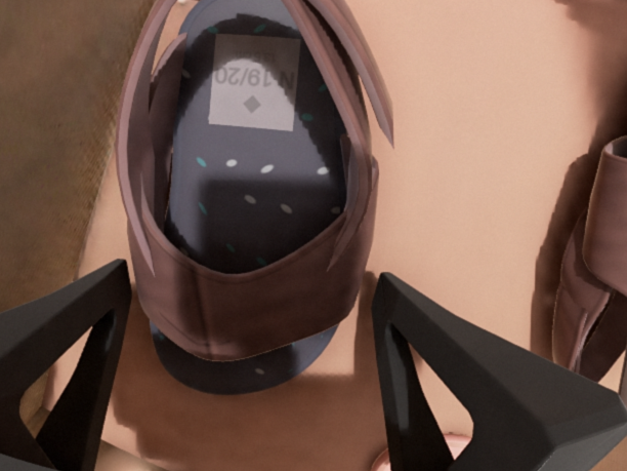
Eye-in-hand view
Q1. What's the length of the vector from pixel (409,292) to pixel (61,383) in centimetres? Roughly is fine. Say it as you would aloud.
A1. Fifteen centimetres

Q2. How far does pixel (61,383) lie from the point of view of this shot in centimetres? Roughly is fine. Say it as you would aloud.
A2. Sixteen centimetres

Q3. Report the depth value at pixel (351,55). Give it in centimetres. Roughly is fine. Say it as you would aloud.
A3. Seven centimetres

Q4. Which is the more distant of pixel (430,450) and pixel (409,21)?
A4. Pixel (409,21)

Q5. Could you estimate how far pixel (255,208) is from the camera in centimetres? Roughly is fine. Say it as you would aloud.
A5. Twelve centimetres

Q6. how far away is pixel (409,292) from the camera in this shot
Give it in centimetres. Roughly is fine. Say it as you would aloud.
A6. Ten centimetres

